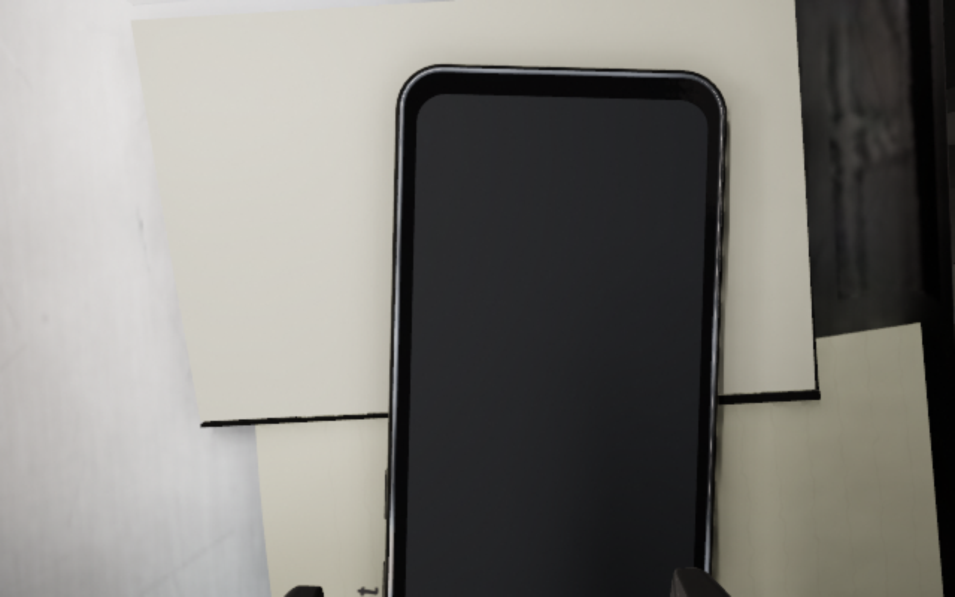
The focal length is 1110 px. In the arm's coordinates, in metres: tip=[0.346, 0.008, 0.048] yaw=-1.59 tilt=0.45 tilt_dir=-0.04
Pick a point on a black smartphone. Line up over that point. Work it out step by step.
Black smartphone: at (569, 458)
Going straight down, the gripper lands at: (486, 415)
Error right in the picture: about 0.019 m
Error up in the picture: about -0.011 m
Picture right, in the arm's axes = (cos(yaw), sin(yaw)) = (cos(-1.59), sin(-1.59)) = (-0.019, -1.000)
Picture up, in the arm's axes = (-sin(yaw), cos(yaw)) = (1.000, -0.019)
Move = error right * picture right + error up * picture up = 0.019 * (-0.019, -1.000) + (-0.011) * (1.000, -0.019) = (-0.011, -0.019) m
Goal = tip + move = (0.346, 0.008) + (-0.011, -0.019) = (0.335, -0.011) m
Distance to move = sqrt((-0.011)^2 + (-0.019)^2) = 0.022 m
Lined up already (within 0.02 m)? 0.022 >= 0.02, so no
